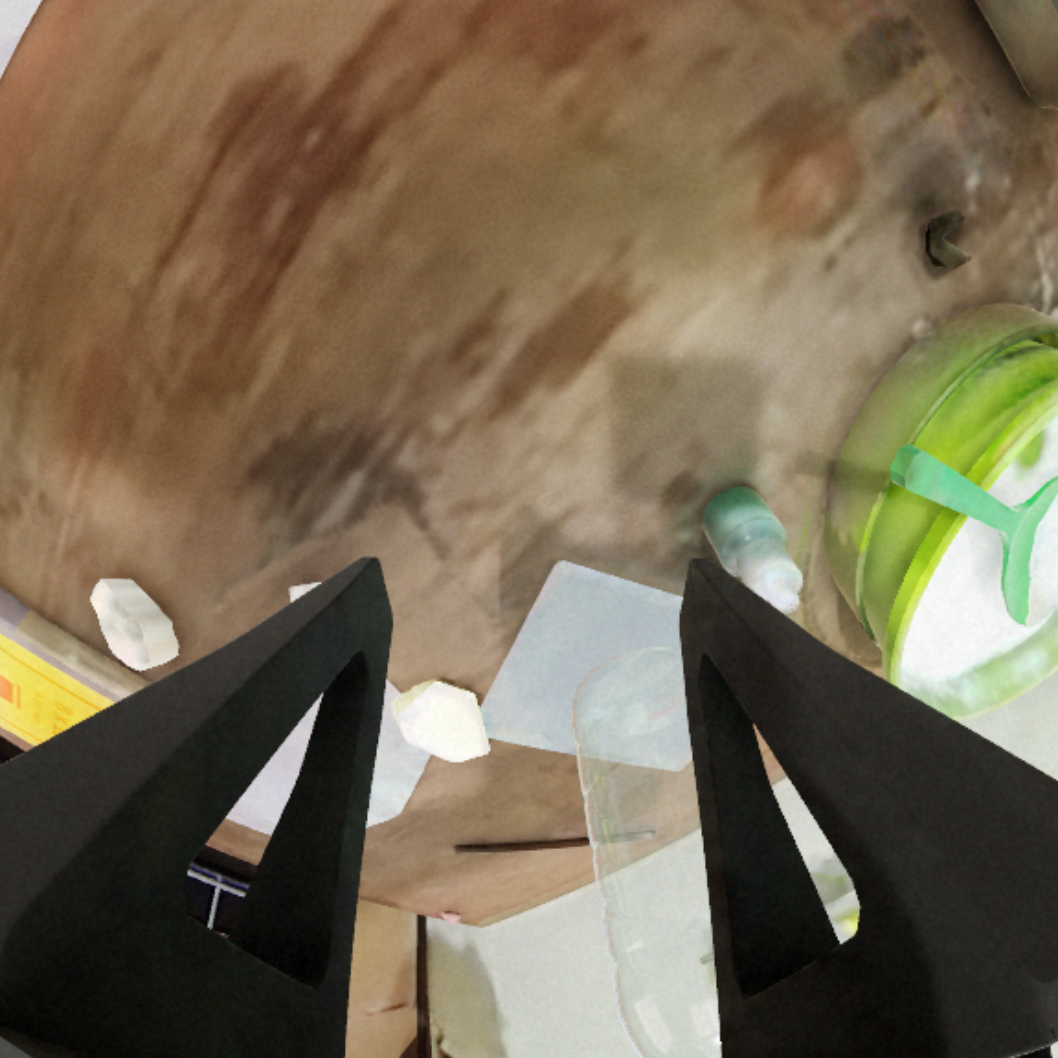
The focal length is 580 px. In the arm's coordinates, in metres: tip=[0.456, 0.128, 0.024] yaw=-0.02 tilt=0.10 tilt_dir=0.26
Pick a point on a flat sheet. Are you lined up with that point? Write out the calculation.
Flat sheet: at (572, 603)
Spot straight below the gripper: (511, 383)
Gap right in the picture ~ 0.018 m
Gap up in the picture ~ -0.083 m
Picture right, in the arm's axes = (cos(yaw), sin(yaw)) = (cos(-0.02), sin(-0.02)) = (1.000, -0.020)
Picture up, in the arm's axes = (-sin(yaw), cos(yaw)) = (0.020, 1.000)
Move = gap right * picture right + gap up * picture up = 0.018 * (1.000, -0.020) + (-0.083) * (0.020, 1.000) = (0.016, -0.083) m
Goal = tip + move = (0.456, 0.128) + (0.016, -0.083) = (0.472, 0.045) m
Length of the move = sqrt(0.016**2 + (-0.083)**2) = 0.085 m
Lined up (within 0.02 m)? 0.085 >= 0.02, so no
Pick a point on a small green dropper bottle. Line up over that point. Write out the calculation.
Small green dropper bottle: at (737, 520)
Spot straight below the gripper: (511, 383)
Gap right in the picture ~ 0.069 m
Gap up in the picture ~ -0.041 m
Picture right, in the arm's axes = (cos(yaw), sin(yaw)) = (cos(-0.02), sin(-0.02)) = (1.000, -0.020)
Picture up, in the arm's axes = (-sin(yaw), cos(yaw)) = (0.020, 1.000)
Move = gap right * picture right + gap up * picture up = 0.069 * (1.000, -0.020) + (-0.041) * (0.020, 1.000) = (0.068, -0.042) m
Goal = tip + move = (0.456, 0.128) + (0.068, -0.042) = (0.524, 0.086) m
Length of the move = sqrt(0.068**2 + (-0.042)**2) = 0.080 m
Lined up already (within 0.02 m)? 0.080 >= 0.02, so no
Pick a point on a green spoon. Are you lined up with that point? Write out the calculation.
Green spoon: at (1053, 540)
Spot straight below the gripper: (511, 383)
Gap right in the picture ~ 0.214 m
Gap up in the picture ~ -0.046 m
Picture right, in the arm's axes = (cos(yaw), sin(yaw)) = (cos(-0.02), sin(-0.02)) = (1.000, -0.020)
Picture up, in the arm's axes = (-sin(yaw), cos(yaw)) = (0.020, 1.000)
Move = gap right * picture right + gap up * picture up = 0.214 * (1.000, -0.020) + (-0.046) * (0.020, 1.000) = (0.213, -0.050) m
Goal = tip + move = (0.456, 0.128) + (0.213, -0.050) = (0.669, 0.078) m
Length of the move = sqrt(0.213**2 + (-0.050)**2) = 0.219 m
Lined up (within 0.02 m)? 0.219 >= 0.02, so no
